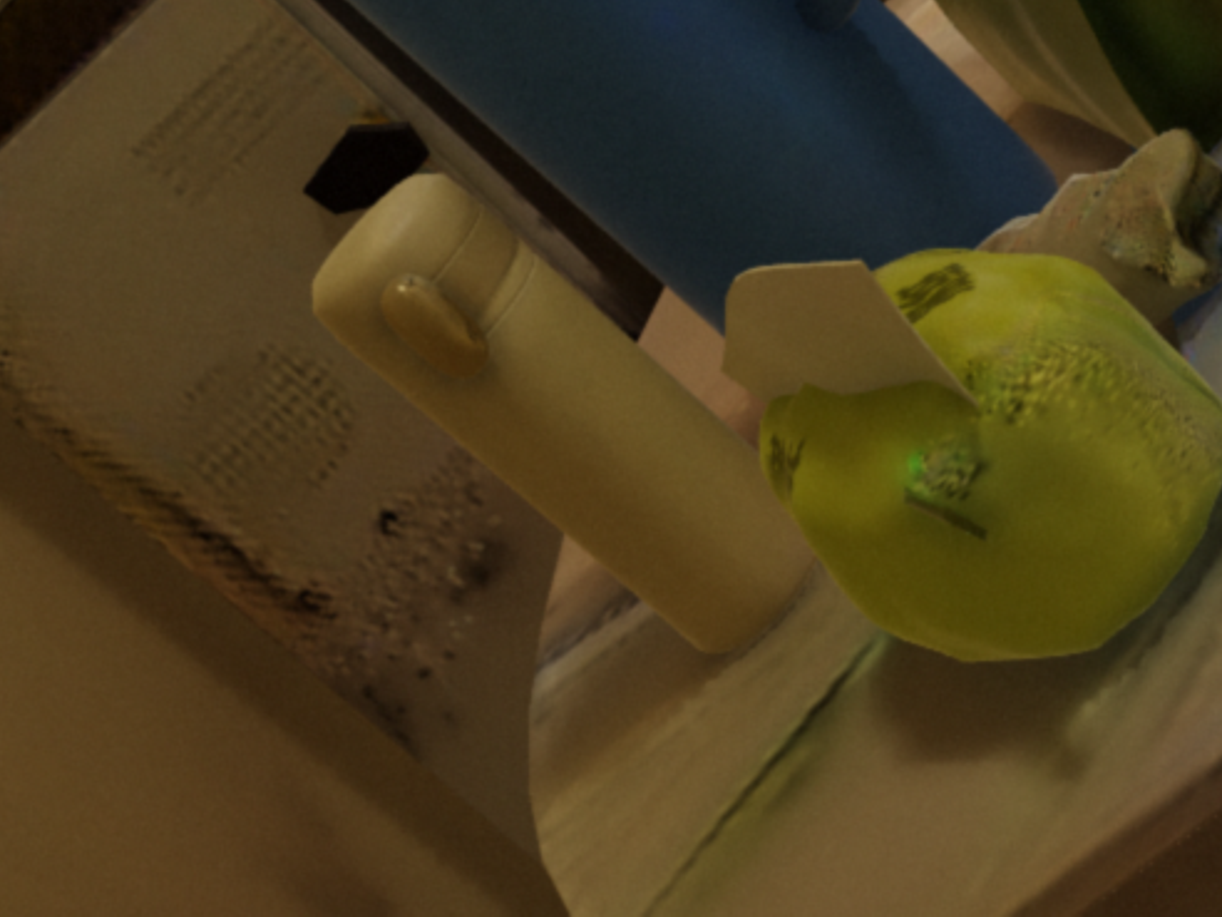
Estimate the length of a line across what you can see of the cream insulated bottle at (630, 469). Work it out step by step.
Real size ≈ 19.4 cm
Edges: (357, 223), (783, 608)
Size in the image = √((783 − 357)² + (608 − 223)²) = 574 px
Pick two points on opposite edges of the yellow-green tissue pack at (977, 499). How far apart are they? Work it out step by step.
Real size ≈ 11.5 cm
Edges: (977, 250), (977, 661)
Size in the image = 661 − 250 = 411 px
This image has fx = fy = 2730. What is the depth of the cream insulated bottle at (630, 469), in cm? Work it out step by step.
Depth = focal length × real size / size in the image = 2730 × 19.4 / 574 = 92.3 cm
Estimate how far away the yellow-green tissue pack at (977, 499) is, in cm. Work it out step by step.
Depth = focal length × real size / size in the image = 2730 × 11.5 / 411 = 76.4 cm
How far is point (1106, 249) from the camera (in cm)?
85.1
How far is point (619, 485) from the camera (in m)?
0.913
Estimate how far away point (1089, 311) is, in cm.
75.0
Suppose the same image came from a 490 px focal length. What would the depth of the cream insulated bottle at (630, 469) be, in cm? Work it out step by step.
Depth = focal length × real size / size in the image = 490 × 19.4 / 574 = 16.6 cm
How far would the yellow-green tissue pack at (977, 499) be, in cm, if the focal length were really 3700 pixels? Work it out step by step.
Depth = focal length × real size / size in the image = 3700 × 11.5 / 411 = 103.5 cm
